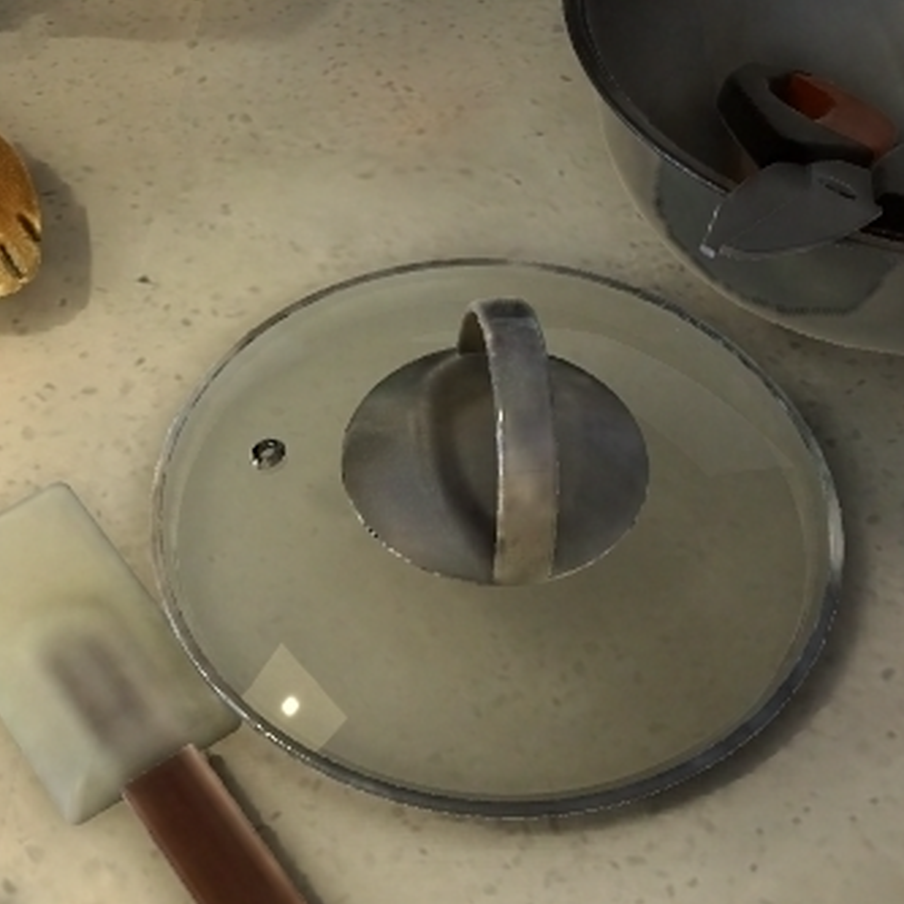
Operator: Does the glass lid surpass 8 cm in width? Reply YES or NO.
Robot: YES
Operator: depth of the glass lid
(Unit: cm) Digits only.
Robot: 31.9
Operator: I'd like to know the distance between the red handled spatula at 9,601 and the kitchen shears at 780,112. (Unit: cm) Digits only.
Robot: 23.7
